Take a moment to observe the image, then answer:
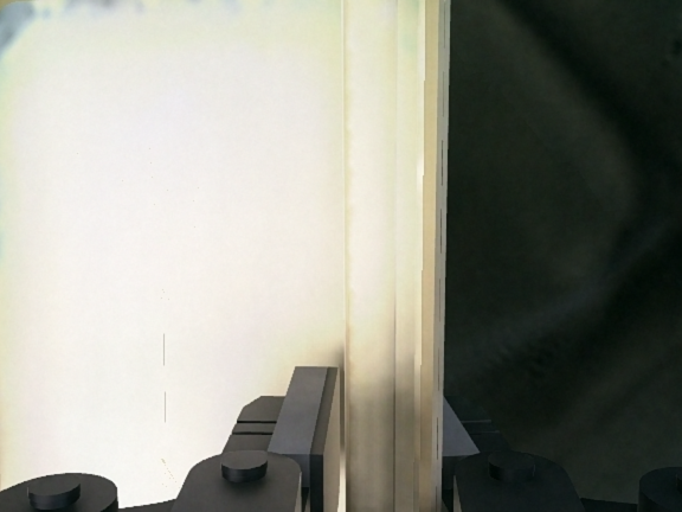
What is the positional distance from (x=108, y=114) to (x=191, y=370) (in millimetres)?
48

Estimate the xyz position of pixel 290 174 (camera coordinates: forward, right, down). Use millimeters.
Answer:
(139, -8, -13)

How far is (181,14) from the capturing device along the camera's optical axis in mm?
142

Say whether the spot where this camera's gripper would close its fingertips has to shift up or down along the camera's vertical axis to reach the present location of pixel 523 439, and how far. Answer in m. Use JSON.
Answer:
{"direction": "down", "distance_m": 0.025}

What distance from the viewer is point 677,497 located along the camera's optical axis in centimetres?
8.5

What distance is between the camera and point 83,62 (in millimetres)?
152

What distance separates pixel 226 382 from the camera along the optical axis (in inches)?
5.92

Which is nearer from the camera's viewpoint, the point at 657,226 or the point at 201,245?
the point at 201,245

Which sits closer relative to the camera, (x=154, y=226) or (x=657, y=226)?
(x=154, y=226)

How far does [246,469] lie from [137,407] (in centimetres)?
7.6

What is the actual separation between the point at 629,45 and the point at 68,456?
181mm

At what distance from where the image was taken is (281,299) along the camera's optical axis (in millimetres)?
143

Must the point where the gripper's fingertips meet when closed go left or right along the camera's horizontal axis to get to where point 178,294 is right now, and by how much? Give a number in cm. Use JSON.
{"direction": "left", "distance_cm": 3.2}

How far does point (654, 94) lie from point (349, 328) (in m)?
0.173

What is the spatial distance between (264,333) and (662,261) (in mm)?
143

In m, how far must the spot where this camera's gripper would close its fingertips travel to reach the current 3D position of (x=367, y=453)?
0.034

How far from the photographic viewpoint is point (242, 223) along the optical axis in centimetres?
14.4

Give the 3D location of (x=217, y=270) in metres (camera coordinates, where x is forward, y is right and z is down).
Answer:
(0.148, -0.021, 0.003)

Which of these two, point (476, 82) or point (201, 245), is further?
point (476, 82)

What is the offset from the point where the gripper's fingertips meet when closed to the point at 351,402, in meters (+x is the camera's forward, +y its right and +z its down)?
(-0.034, -0.002, -0.012)

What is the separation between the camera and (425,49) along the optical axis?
0.249 ft

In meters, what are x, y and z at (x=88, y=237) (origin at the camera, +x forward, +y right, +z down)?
(0.158, -0.046, -0.003)

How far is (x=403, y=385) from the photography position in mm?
90

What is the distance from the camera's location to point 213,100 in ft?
0.467

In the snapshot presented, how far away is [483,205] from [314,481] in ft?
0.492

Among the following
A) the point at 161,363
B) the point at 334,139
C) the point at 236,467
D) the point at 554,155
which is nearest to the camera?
the point at 236,467

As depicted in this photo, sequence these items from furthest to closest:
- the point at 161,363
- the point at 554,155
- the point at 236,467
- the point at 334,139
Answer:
1. the point at 554,155
2. the point at 161,363
3. the point at 334,139
4. the point at 236,467
